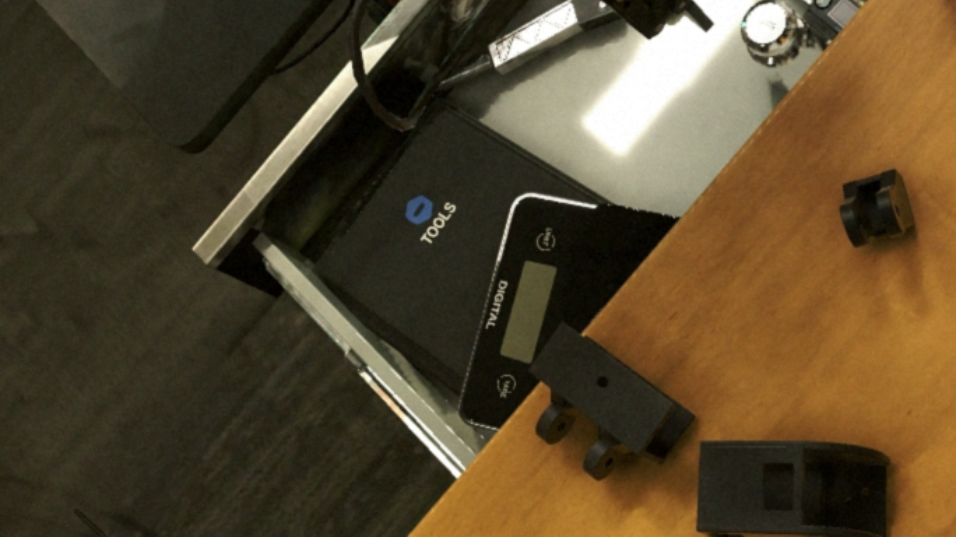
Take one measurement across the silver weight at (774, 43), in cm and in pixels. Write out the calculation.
Real span ≈ 3.9 cm
Edges: (756, 62), (802, 16)
Span in the image = √((802 − 756)² + (62 − 16)²) = 65 px
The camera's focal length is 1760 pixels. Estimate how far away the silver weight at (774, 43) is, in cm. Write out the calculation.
Distance from the camera = focal length × real span / span in the image = 1760 × 3.9 / 65 = 105.6 cm
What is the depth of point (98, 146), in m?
2.37
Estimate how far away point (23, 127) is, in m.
2.44
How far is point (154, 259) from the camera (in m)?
2.27
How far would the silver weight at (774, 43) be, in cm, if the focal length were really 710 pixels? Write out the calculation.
Distance from the camera = focal length × real span / span in the image = 710 × 3.9 / 65 = 42.6 cm
